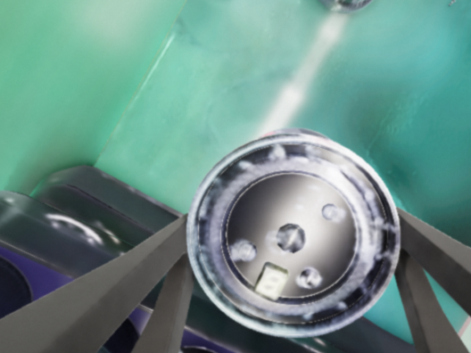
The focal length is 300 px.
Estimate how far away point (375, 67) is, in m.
0.315
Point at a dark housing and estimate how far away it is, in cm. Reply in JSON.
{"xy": [297, 233], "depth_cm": 10.2}
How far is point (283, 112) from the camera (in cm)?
31.2
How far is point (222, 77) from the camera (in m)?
0.302
